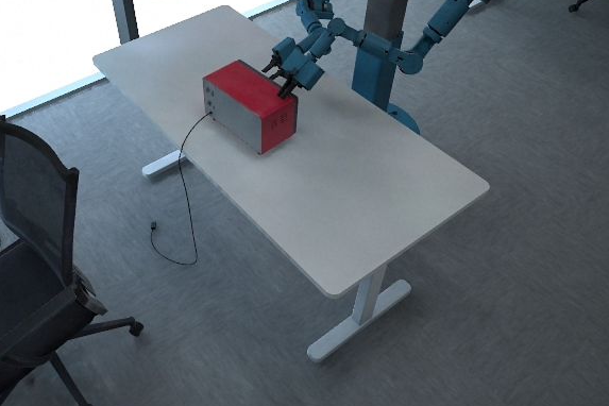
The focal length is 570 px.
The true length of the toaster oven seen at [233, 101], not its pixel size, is 0.4 m.
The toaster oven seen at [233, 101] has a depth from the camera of 2.1 m.
